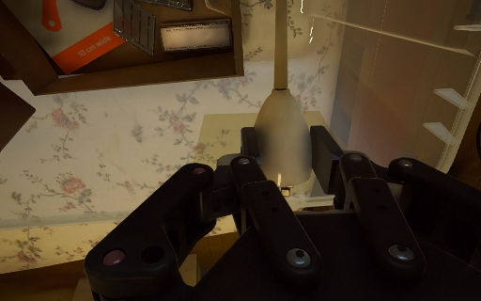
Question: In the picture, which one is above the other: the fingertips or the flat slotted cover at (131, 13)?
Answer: the flat slotted cover at (131, 13)

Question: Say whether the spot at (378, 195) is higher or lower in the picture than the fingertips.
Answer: lower

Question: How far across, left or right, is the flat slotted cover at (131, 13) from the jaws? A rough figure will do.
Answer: left 14 centimetres

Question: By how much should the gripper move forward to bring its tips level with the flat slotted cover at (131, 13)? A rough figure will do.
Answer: 24 centimetres

